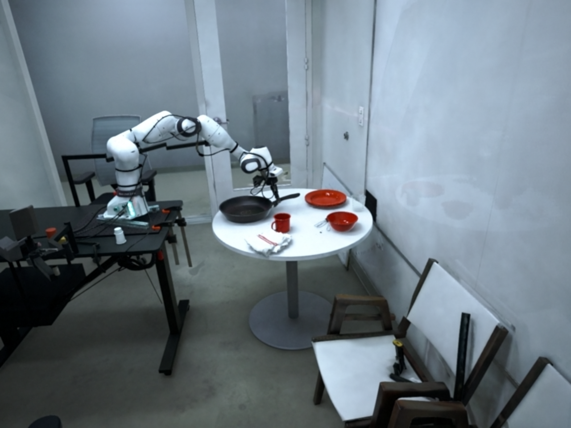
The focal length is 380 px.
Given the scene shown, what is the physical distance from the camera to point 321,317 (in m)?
2.46

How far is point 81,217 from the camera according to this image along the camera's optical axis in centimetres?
210.4

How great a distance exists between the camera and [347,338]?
1722 mm

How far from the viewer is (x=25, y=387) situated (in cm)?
205.9

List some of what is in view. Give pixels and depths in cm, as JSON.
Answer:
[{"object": "red mug", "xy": [283, 219], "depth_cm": 206.3}, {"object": "black pan", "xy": [249, 212], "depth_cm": 225.1}, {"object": "white cloth", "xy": [259, 245], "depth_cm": 181.5}, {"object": "red bowl", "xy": [336, 217], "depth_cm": 208.8}, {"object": "red plate", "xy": [333, 197], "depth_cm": 242.0}]

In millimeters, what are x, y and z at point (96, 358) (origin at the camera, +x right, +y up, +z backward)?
(-1107, -848, -2235)

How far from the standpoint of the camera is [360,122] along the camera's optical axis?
2549 millimetres

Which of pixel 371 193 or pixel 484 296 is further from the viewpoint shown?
pixel 371 193

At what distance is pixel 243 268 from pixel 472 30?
2286 millimetres

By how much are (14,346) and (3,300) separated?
42.6 centimetres

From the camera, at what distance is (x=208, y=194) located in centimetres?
380.1

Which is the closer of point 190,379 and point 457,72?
point 457,72

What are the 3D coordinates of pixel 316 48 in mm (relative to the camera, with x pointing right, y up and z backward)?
(282, 1486, -3421)

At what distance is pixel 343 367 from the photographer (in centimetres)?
160.1

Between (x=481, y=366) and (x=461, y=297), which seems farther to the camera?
(x=461, y=297)

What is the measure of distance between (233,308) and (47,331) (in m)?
1.20

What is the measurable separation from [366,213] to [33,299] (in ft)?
6.12

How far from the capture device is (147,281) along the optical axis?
2.96m
